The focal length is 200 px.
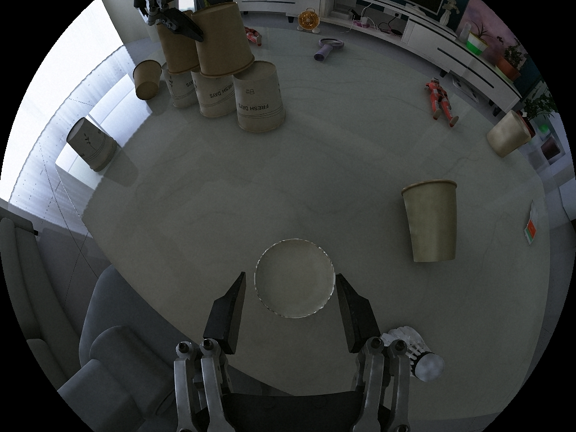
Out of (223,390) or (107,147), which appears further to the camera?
(107,147)

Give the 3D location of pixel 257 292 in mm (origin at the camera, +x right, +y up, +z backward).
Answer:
(-19, -49, -121)

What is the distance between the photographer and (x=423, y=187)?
0.173 meters

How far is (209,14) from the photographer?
0.369 feet

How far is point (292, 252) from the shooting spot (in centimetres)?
13.2

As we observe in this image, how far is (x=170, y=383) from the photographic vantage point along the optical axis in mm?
246

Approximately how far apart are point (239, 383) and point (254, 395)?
0.370 metres

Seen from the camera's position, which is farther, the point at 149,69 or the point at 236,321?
the point at 149,69

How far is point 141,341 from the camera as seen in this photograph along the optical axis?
0.309 m

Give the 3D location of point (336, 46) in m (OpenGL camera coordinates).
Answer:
(0.113, 0.392, -0.338)

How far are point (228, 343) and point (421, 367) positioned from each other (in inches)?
6.30

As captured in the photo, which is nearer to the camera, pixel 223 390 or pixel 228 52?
pixel 223 390

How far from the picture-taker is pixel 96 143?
0.216 m

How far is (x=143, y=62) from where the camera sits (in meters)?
0.264

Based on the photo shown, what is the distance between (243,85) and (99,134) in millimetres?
282

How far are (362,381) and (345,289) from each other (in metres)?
0.058

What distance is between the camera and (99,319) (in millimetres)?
314
